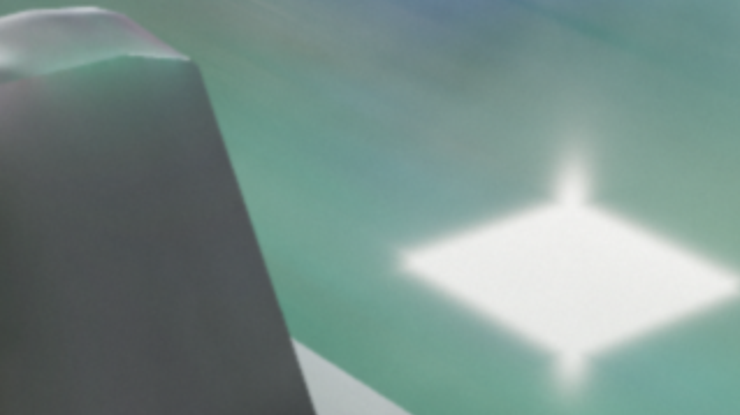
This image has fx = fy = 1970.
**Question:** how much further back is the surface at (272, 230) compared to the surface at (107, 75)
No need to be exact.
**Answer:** Looks like 0.12 metres.

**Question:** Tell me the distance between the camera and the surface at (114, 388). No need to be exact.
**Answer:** Approximately 0.29 metres.

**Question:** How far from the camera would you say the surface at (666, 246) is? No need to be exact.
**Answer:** About 0.41 metres.

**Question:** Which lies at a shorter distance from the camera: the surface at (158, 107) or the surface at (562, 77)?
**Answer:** Closer: the surface at (158, 107)

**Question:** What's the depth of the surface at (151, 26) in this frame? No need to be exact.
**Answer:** Around 0.52 metres.

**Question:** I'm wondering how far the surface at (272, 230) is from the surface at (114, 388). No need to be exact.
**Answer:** Somewhere around 0.13 metres.

